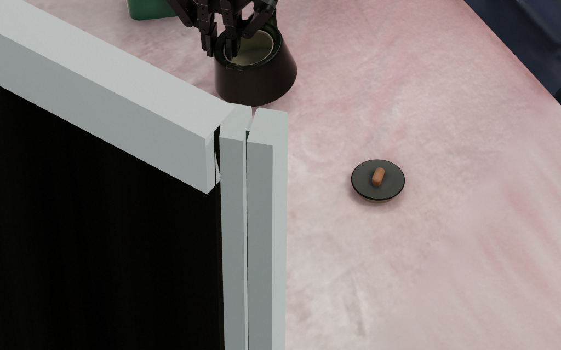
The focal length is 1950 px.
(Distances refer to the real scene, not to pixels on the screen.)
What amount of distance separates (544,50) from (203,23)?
548 mm

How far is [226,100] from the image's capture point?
2.207 m

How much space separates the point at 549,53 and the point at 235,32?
52.4 cm

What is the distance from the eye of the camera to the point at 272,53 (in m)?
2.173

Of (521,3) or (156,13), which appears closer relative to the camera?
(156,13)

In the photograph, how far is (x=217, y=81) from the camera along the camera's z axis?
2.205 m

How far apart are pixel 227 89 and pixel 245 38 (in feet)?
0.218

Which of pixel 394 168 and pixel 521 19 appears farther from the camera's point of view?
pixel 521 19

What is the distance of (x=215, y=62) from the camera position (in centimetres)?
219.2

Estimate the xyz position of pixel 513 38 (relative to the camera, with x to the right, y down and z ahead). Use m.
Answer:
(0.303, -0.179, 2.546)

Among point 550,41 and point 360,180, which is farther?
point 550,41

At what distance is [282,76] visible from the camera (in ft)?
7.179

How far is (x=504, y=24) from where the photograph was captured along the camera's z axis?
2.558m

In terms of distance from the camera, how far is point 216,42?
2.200 metres

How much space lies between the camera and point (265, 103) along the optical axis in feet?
7.197

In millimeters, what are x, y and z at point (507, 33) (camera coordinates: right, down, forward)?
(297, -185, 2552)

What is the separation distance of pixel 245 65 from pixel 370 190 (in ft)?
0.661
